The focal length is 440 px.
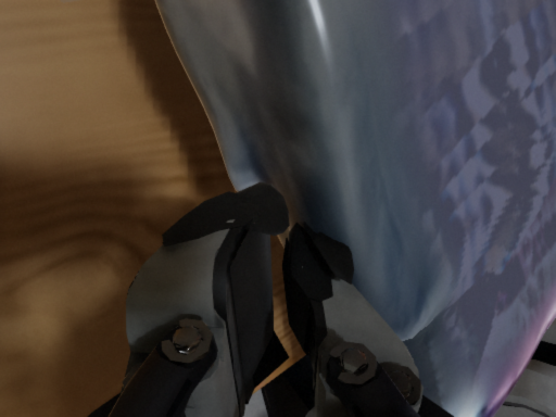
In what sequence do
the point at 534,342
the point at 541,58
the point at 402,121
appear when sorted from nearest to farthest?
the point at 402,121
the point at 541,58
the point at 534,342

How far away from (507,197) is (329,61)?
0.095 meters

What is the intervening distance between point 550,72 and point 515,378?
12.2 centimetres

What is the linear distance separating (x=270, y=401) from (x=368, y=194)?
2.969 ft

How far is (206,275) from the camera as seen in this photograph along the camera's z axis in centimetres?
8.4

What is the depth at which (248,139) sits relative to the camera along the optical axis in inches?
4.97

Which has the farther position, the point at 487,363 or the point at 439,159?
the point at 487,363

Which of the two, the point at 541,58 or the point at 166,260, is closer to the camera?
the point at 166,260

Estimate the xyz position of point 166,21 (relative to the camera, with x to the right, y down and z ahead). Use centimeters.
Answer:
(-2.9, -4.9, 11.7)

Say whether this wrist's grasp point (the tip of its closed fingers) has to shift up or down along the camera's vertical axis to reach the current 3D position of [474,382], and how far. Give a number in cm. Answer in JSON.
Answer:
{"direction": "down", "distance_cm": 5.6}

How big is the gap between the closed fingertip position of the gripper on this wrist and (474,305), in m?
0.077

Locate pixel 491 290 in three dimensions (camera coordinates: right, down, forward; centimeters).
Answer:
(7.8, 3.0, 16.1)

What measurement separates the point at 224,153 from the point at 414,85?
57mm

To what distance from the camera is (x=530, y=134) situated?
6.21 inches

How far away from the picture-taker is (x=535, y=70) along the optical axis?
0.499 feet

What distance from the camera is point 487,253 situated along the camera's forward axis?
0.153m

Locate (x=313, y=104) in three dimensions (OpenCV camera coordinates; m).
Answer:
(0.008, -0.024, 0.102)

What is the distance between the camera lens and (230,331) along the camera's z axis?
3.58 inches

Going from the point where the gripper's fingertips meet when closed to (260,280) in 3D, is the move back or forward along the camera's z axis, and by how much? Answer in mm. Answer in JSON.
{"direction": "back", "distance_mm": 27}

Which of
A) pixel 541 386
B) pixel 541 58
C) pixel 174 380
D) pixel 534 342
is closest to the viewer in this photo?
pixel 174 380

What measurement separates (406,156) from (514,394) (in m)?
0.333

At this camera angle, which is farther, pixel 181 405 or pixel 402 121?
pixel 402 121

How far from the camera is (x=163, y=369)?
0.072m

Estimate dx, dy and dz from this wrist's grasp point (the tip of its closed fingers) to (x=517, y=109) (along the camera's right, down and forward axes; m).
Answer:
(0.079, -0.042, 0.017)

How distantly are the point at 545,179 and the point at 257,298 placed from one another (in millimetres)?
130

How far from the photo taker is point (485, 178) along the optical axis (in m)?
0.145

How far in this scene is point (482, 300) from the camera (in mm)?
160
